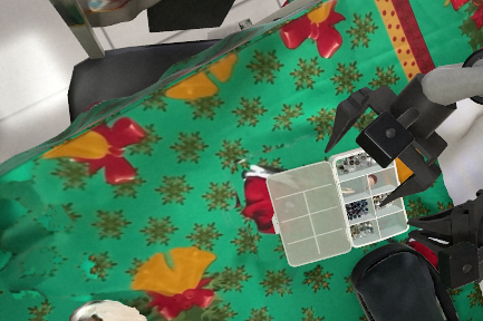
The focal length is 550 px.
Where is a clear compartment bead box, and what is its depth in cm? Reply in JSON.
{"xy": [319, 221], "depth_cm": 77.4}
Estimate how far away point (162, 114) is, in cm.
70.7
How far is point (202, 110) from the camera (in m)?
0.720
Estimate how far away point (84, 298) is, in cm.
72.9
